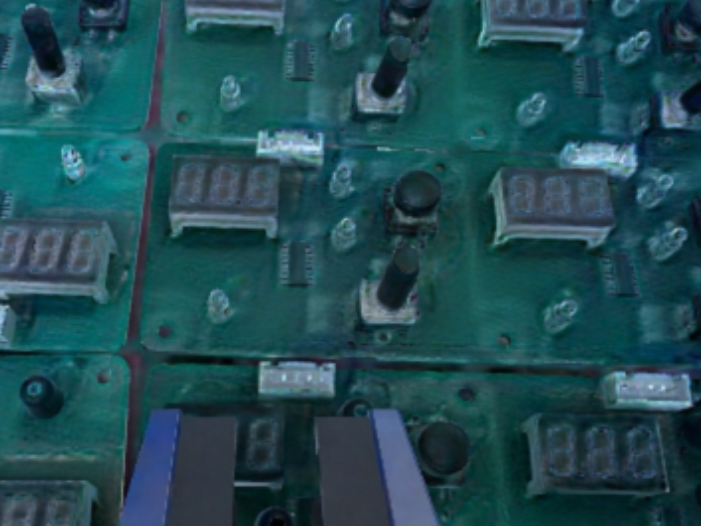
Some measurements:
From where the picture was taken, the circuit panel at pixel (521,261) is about 172 mm away.
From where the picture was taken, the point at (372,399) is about 156 mm away.
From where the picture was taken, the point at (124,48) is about 179 mm away.
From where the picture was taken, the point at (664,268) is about 176 mm away.
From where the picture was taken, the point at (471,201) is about 178 mm away.
